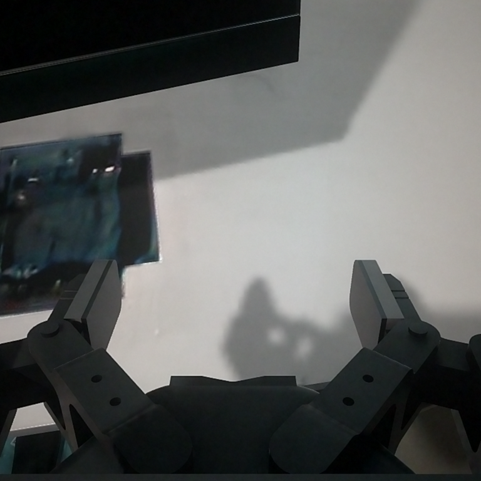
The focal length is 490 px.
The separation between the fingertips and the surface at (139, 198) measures 225mm.
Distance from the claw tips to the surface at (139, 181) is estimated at 236mm.
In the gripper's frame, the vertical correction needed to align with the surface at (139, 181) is 46mm down.
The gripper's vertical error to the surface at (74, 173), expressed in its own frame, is 41mm down.
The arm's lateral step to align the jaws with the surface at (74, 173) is 135mm left.
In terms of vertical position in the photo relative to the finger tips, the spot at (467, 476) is further down.
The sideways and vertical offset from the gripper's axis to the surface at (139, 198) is 79mm left and 55mm down.
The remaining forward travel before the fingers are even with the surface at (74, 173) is 224mm.
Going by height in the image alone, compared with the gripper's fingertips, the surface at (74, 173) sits higher.
